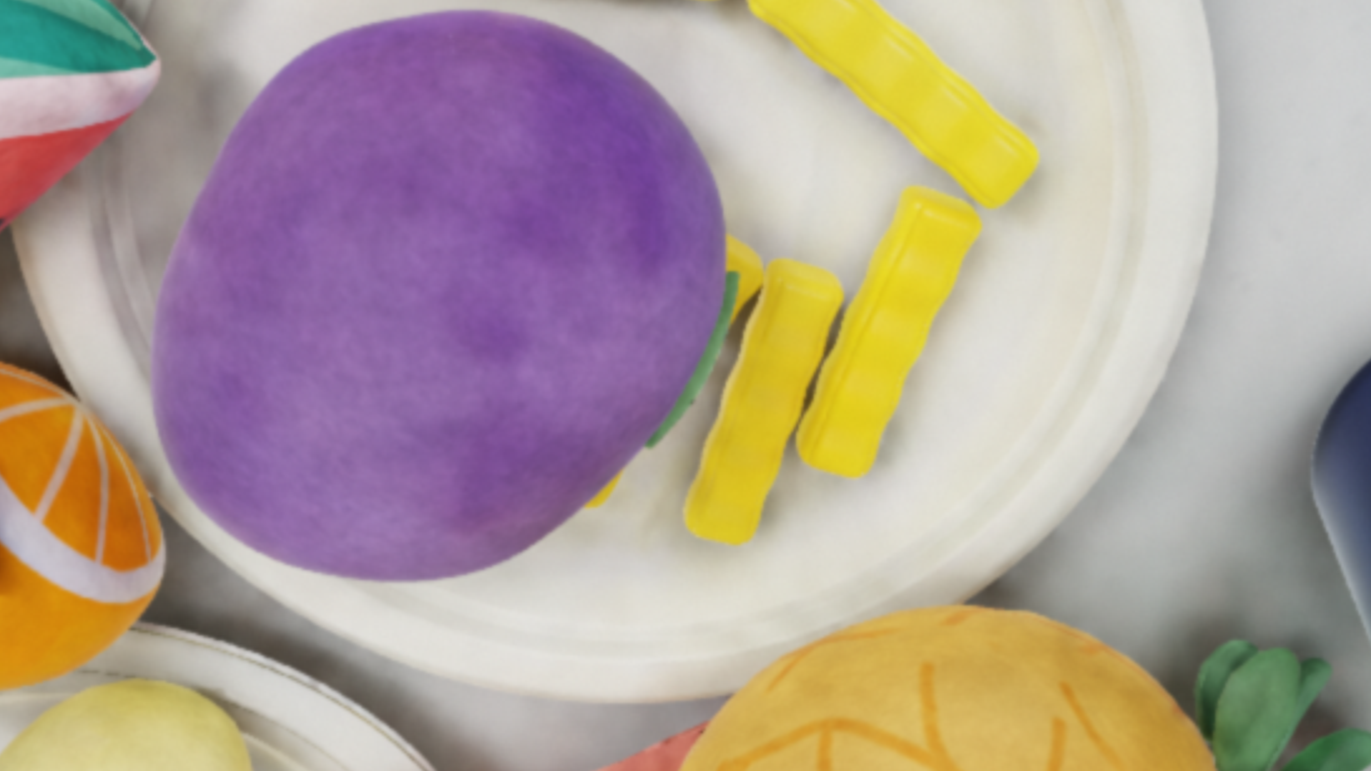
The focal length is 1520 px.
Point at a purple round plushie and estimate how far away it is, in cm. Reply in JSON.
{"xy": [450, 259], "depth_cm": 18.4}
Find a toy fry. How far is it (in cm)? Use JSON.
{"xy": [847, 423], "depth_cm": 26.1}
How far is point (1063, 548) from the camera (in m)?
0.299
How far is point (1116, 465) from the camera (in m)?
0.290
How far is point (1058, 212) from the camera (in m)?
0.252
